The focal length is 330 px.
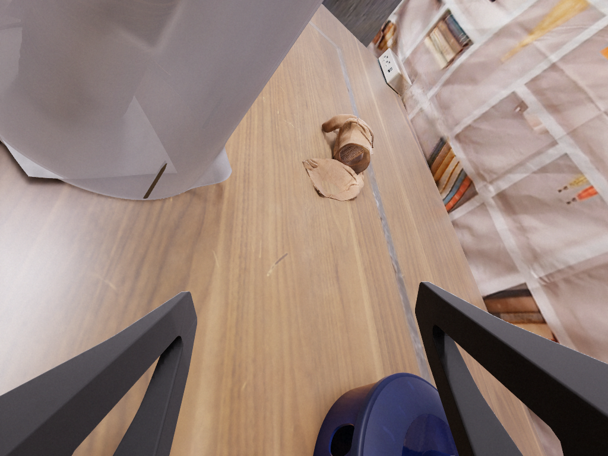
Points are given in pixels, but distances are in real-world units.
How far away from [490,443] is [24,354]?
0.636 ft

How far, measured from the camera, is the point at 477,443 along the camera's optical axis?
0.084 meters

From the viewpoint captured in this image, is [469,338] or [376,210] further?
[376,210]

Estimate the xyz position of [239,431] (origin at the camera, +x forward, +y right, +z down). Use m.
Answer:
(0.202, -0.040, 0.126)

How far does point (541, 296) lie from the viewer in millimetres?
530

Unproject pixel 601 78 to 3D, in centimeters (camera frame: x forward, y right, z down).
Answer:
(54.5, 49.7, -25.0)

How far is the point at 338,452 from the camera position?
24.0cm

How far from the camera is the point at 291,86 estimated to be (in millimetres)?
501

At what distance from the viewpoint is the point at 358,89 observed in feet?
2.389

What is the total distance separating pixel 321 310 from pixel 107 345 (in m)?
0.242

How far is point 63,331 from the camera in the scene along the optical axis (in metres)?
0.169

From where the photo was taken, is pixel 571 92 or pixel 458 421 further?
pixel 571 92

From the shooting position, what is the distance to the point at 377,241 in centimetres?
43.9

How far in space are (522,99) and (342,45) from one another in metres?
0.435

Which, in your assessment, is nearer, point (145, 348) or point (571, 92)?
point (145, 348)

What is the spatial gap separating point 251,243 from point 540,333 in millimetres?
505

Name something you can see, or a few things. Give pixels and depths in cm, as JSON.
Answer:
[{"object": "white paper", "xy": [37, 171], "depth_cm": 19.4}]

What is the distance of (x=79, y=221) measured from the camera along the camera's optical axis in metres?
0.200
